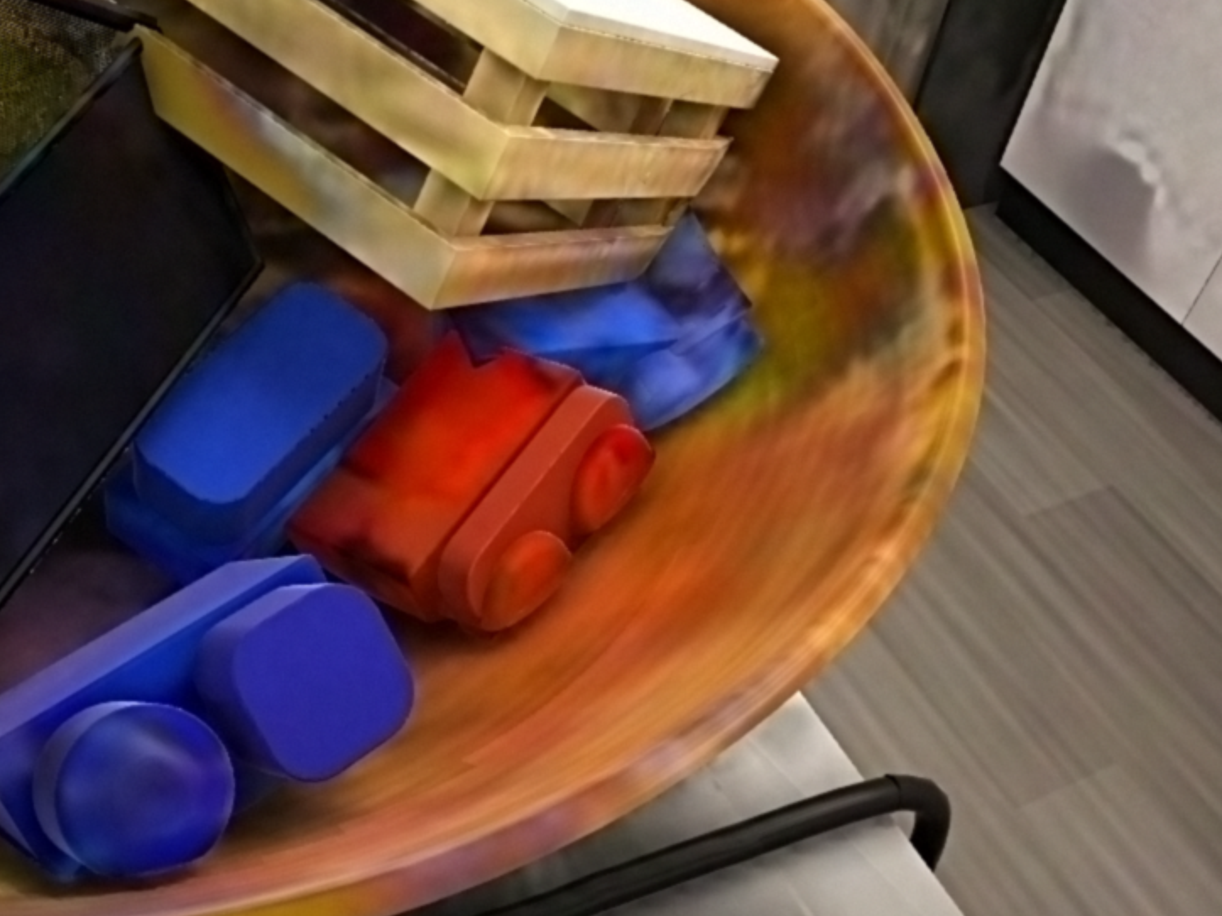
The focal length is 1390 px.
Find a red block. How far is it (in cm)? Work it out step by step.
Pixel: (499, 467)
Edges: (381, 601), (578, 370)
Size in pixels = sqrt((578 - 381)^2 + (601 - 370)^2) = 304 px
Physical size: about 6.6 cm
Distance from the camera = focal length * physical size / size in pixels = 1390 * 6.6 / 304 = 30.2 cm
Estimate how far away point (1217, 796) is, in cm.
153.3
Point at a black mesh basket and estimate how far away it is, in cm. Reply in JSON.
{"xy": [159, 227], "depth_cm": 27.2}
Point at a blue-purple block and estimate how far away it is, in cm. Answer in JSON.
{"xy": [210, 705], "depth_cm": 22.3}
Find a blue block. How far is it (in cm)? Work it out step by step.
Pixel: (225, 418)
Edges: (155, 565), (349, 302)
Size in pixels = sqrt((349 - 155)^2 + (565 - 302)^2) = 327 px
Physical size: about 7.0 cm
Distance from the camera = focal length * physical size / size in pixels = 1390 * 7.0 / 327 = 29.8 cm
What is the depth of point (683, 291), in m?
0.329
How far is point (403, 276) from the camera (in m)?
0.258
